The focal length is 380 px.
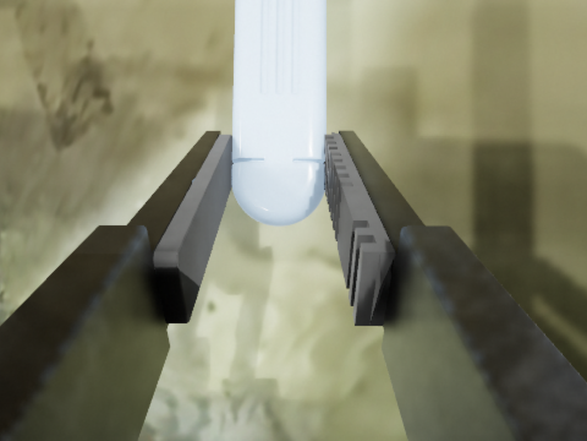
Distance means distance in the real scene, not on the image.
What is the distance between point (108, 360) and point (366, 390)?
0.535 feet

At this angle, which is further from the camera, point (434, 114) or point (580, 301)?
point (434, 114)

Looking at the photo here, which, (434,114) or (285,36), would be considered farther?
(434,114)

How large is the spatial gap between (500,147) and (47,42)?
0.958 feet

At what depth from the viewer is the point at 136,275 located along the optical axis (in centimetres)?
4.0

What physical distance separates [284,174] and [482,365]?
0.068 meters

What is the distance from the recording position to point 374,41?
198mm

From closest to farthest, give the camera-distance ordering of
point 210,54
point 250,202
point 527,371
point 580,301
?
point 527,371
point 250,202
point 580,301
point 210,54

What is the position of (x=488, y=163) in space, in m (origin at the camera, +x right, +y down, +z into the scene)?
(0.089, -0.026, 0.176)

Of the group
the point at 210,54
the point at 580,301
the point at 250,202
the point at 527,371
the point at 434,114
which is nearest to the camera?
the point at 527,371

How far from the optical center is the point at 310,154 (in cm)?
9.0

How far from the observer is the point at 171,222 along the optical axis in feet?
0.172

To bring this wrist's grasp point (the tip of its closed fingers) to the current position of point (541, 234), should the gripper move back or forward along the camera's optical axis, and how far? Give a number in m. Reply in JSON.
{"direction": "forward", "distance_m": 0.071}

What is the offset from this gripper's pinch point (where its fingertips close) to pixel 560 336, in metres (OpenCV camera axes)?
(0.114, 0.064, 0.064)

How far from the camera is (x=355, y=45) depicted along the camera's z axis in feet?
0.656

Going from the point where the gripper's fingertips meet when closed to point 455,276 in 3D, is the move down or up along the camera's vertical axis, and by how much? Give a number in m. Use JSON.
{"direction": "down", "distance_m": 0.022}

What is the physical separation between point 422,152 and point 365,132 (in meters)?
0.030

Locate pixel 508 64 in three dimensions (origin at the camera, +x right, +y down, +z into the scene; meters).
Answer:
(0.100, -0.073, 0.180)

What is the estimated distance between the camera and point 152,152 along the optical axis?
22.2cm

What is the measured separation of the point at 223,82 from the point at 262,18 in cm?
13.1

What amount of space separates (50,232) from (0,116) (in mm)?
99

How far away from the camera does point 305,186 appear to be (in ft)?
0.293

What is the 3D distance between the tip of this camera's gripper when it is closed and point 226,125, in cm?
12.7

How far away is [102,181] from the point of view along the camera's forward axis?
8.98 inches

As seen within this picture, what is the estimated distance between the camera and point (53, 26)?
25.7 cm

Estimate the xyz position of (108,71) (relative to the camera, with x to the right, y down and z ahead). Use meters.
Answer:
(-0.120, -0.096, 0.239)

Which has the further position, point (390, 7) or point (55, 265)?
point (55, 265)
